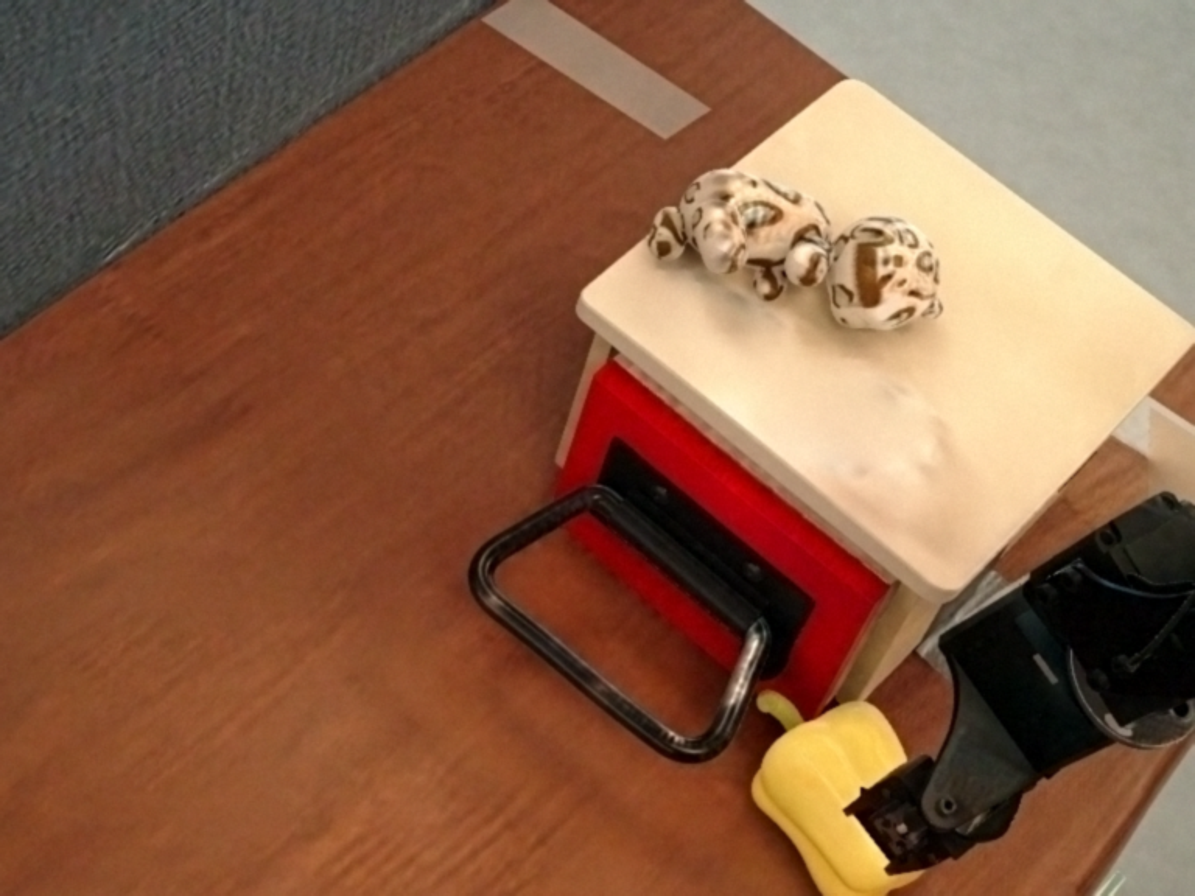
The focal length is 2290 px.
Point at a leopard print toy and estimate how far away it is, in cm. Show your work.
Location: (725, 227)
Opposite edges: (661, 210), (936, 290)
Size in pixels = sqrt((936 - 661)^2 + (290 - 210)^2) = 286 px
Physical size ≈ 9.1 cm
Depth = focal length * physical size / size in pixels = 2290 * 9.1 / 286 = 72.9 cm
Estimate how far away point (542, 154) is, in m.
0.888
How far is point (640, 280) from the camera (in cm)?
73.0
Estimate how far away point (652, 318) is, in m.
0.723
